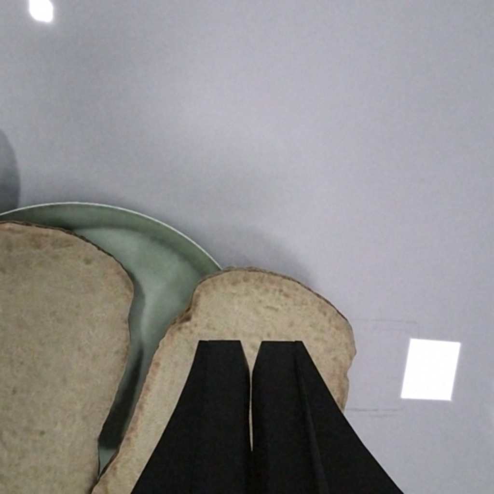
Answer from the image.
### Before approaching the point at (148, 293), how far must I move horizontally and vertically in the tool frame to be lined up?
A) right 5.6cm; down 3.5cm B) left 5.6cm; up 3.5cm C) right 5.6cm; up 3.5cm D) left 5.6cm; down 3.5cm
D)

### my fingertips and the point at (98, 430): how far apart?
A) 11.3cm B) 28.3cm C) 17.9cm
A)

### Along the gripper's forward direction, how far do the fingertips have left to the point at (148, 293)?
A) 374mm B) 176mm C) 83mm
C)

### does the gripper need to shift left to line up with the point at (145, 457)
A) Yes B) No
A)

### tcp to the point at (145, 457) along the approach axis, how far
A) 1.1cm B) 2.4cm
B)

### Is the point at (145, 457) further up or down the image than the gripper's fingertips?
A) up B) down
B)

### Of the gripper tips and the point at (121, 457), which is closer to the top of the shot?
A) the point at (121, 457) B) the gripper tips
B)

